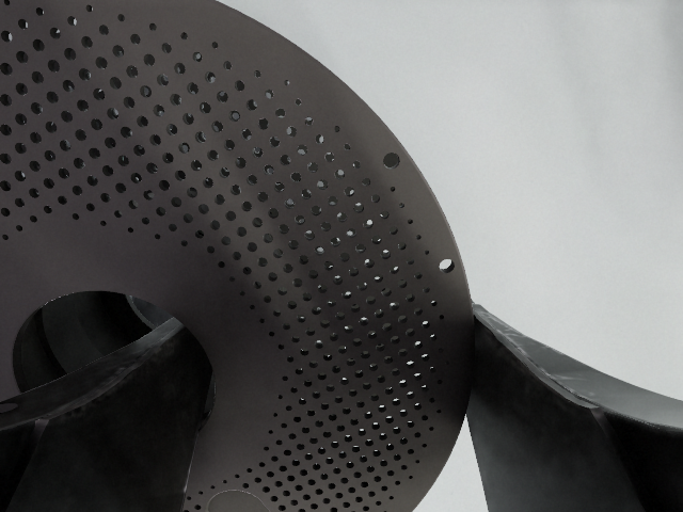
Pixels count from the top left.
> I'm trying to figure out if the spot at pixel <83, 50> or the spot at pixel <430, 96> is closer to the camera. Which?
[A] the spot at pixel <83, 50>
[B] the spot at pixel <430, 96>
[A] the spot at pixel <83, 50>
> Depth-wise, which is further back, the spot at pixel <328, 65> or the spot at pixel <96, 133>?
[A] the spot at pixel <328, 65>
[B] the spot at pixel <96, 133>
[A] the spot at pixel <328, 65>
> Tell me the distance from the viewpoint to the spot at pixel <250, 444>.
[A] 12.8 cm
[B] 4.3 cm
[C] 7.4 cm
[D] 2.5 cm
[A] 12.8 cm
